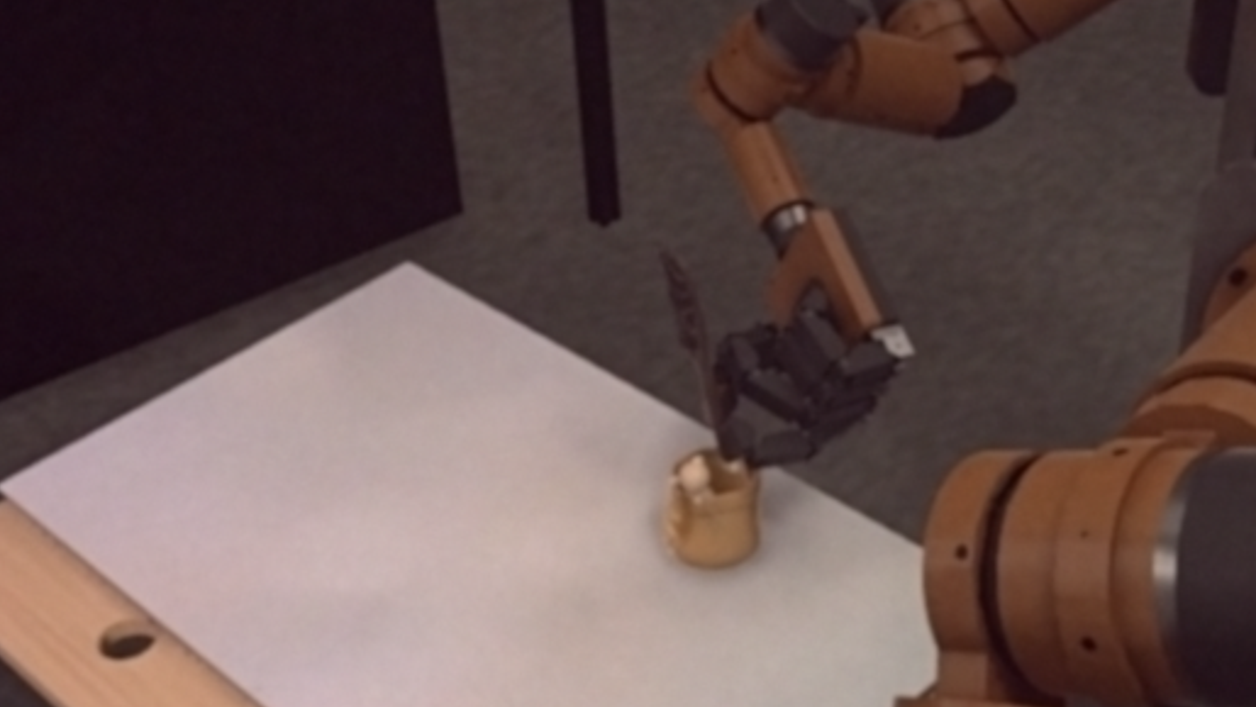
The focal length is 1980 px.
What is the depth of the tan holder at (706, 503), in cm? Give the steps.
Actual span: about 10.8 cm
Opposite edges: (712, 446), (712, 570)
Span in the image = 570 - 446 = 124 px
Distance = focal length * actual span / span in the image = 1980 * 10.8 / 124 = 172.5 cm
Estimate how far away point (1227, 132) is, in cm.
143.3
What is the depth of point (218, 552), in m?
1.75
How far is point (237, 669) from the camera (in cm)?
162.7
